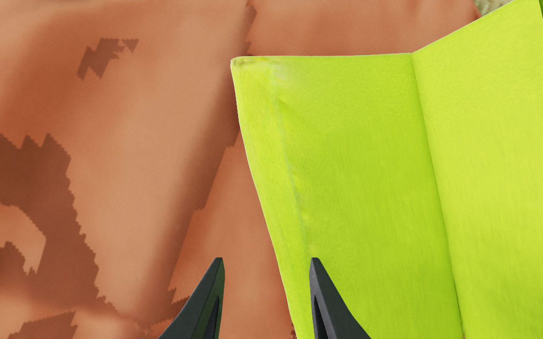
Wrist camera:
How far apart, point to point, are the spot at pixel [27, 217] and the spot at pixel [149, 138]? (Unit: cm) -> 9.2 cm
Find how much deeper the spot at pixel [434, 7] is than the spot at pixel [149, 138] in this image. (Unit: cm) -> 3.1 cm
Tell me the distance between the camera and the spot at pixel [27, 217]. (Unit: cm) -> 17.1 cm
